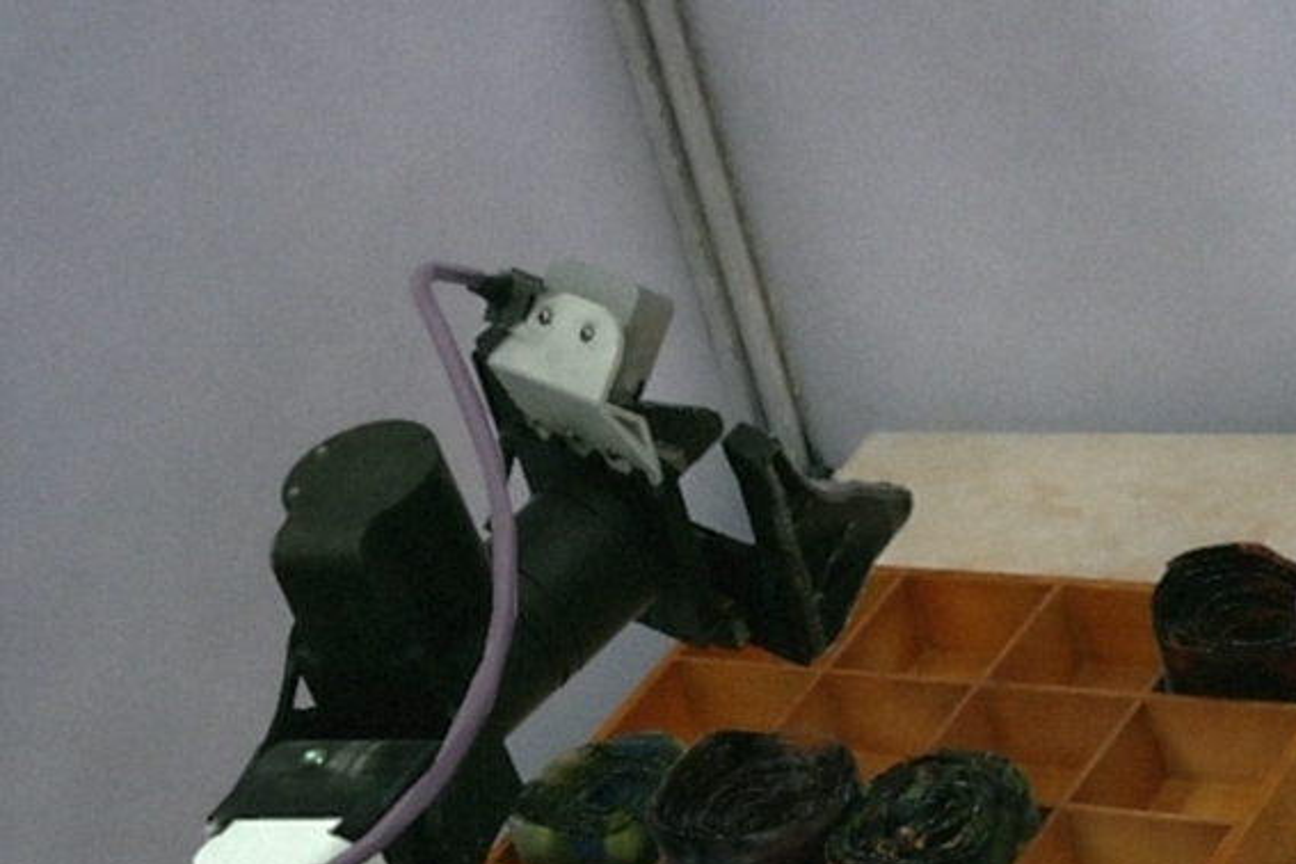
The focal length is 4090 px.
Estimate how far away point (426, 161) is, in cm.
194.6
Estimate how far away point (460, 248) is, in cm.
197.4
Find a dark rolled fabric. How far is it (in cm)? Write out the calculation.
Location: (913, 835)
Edges: (834, 819), (1030, 841)
Size in the image = sqrt((1030 - 834)^2 + (841 - 819)^2) = 197 px
Physical size ≈ 8.6 cm
Depth = focal length * physical size / size in the image = 4090 * 8.6 / 197 = 178.5 cm
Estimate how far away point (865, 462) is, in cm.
217.4
